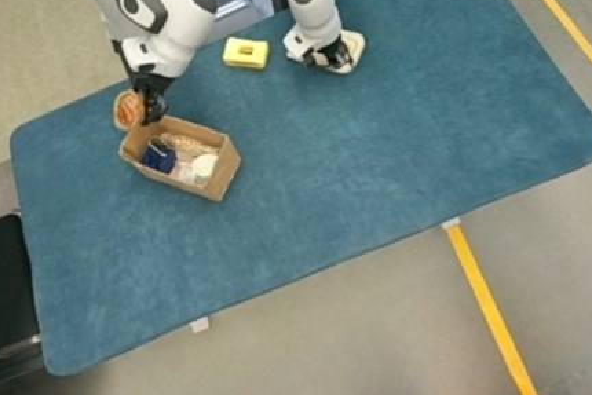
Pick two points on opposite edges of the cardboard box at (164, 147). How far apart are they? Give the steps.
Actual size ~ 27.9 cm
Endpoints: (126, 134), (235, 172)
Size in pixels = sqrt((235 - 126)**2 + (172 - 134)**2) = 115 px
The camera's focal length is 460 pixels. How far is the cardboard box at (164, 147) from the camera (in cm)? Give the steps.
Depth = focal length * actual size / size in pixels = 460 * 27.9 / 115 = 111.6 cm
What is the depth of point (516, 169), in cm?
105.8
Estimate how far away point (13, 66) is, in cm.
241.8
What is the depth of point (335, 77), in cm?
121.4
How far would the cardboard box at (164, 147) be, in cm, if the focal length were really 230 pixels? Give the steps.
Depth = focal length * actual size / size in pixels = 230 * 27.9 / 115 = 55.8 cm
